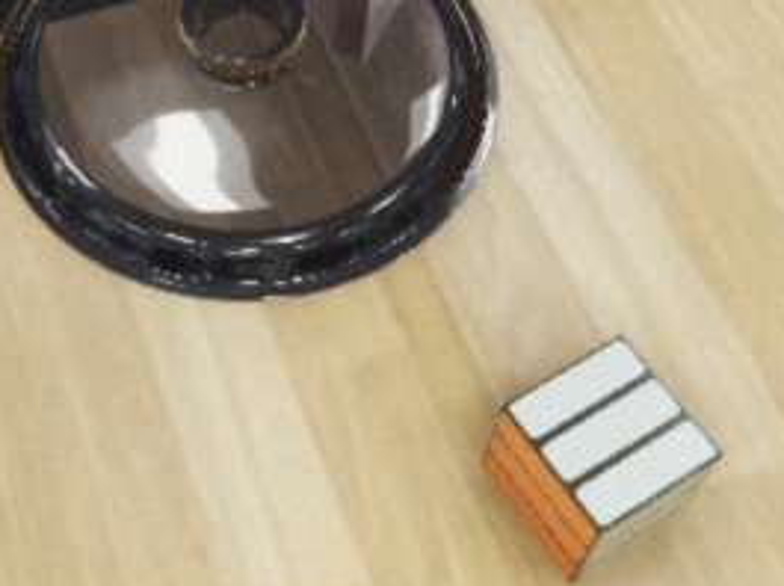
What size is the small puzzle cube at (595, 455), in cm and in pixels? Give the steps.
Real size ≈ 4.0 cm
Edge pixels: (517, 514), (674, 397)
Apparent size = √((674 - 517)² + (514 - 397)²) = 196 px
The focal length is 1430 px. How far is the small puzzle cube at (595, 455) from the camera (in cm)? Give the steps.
Depth = focal length × real size / apparent size = 1430 × 4.0 / 196 = 29.2 cm
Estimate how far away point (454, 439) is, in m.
0.301
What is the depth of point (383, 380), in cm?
30.9
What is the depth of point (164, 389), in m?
0.310
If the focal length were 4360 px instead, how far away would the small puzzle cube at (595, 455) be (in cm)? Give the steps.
Depth = focal length × real size / apparent size = 4360 × 4.0 / 196 = 89.0 cm
